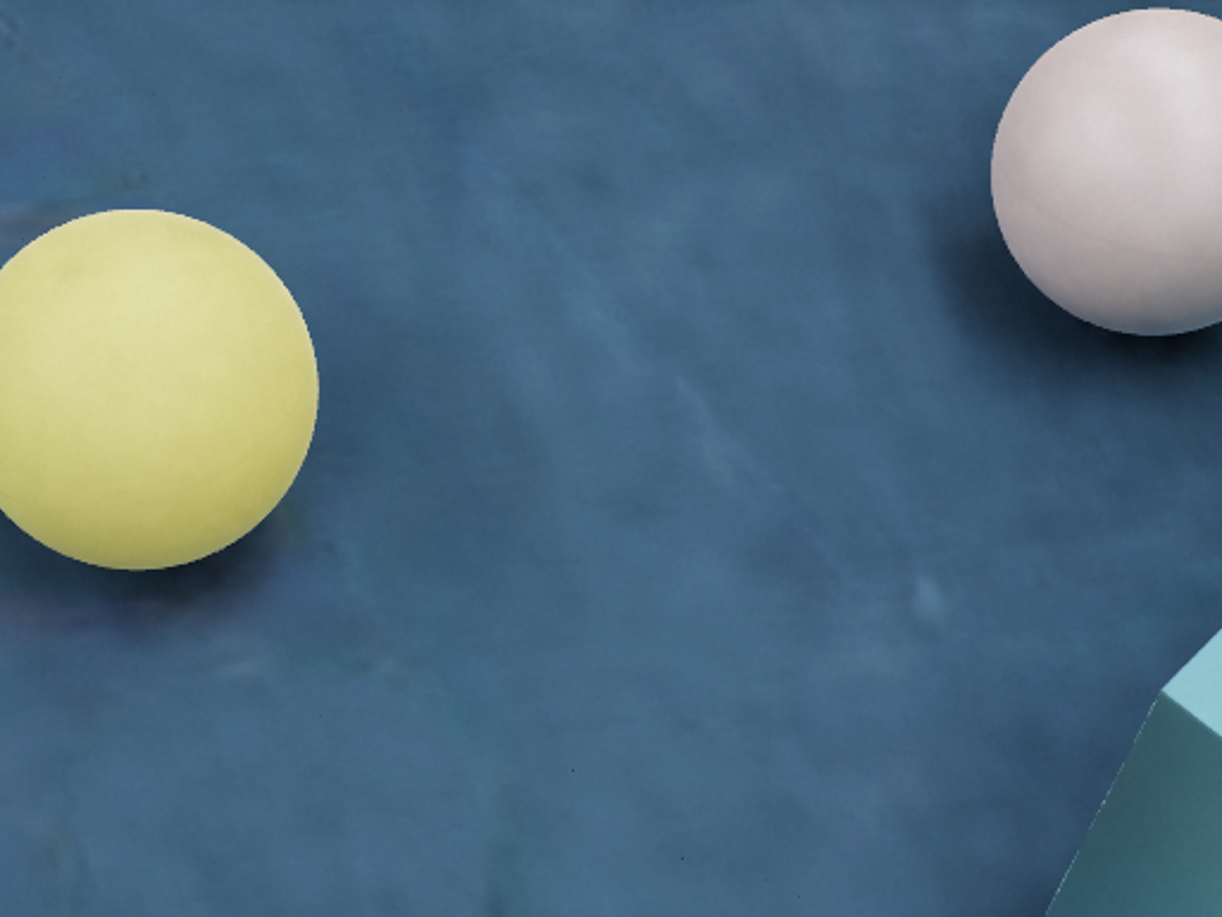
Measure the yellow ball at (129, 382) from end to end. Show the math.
Actual size: about 6.1 cm
Opposite edges: (8, 262), (264, 517)
Size in pixels = sqrt((264 - 8)^2 + (517 - 262)^2) = 361 px
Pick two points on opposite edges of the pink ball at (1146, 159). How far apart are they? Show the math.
Actual size: about 6.2 cm
Opposite edges: (1146, 9), (1146, 335)
Size in pixels = 335 - 9 = 326 px
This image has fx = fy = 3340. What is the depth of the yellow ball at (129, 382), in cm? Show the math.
Distance from the camera = focal length * actual size / size in pixels = 3340 * 6.1 / 361 = 56.4 cm
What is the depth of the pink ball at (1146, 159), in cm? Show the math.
Distance from the camera = focal length * actual size / size in pixels = 3340 * 6.2 / 326 = 63.5 cm
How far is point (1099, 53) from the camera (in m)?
0.634
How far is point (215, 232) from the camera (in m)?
0.576
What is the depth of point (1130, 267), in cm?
63.1
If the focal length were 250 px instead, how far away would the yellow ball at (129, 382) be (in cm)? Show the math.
Distance from the camera = focal length * actual size / size in pixels = 250 * 6.1 / 361 = 4.2 cm
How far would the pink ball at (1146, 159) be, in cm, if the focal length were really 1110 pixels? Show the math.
Distance from the camera = focal length * actual size / size in pixels = 1110 * 6.2 / 326 = 21.1 cm
